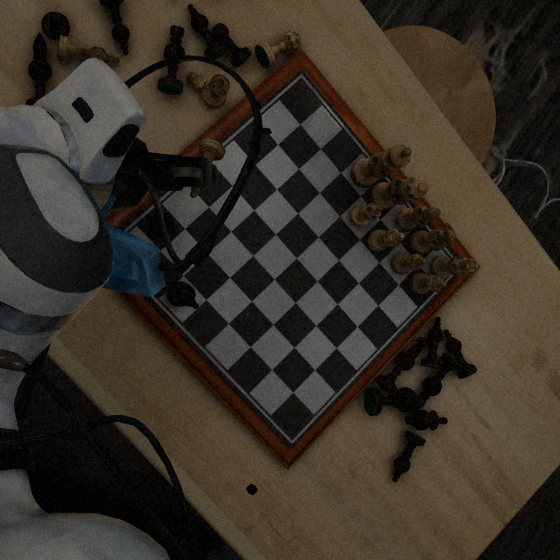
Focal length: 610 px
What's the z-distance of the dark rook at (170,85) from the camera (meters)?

approximately 0.715 m

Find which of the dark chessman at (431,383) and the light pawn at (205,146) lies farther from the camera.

the dark chessman

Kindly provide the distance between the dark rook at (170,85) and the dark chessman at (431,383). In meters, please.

approximately 0.502 m

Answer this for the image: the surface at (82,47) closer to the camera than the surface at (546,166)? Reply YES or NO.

YES

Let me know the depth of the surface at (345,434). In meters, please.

approximately 0.799 m

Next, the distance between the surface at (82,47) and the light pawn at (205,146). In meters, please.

approximately 0.209 m

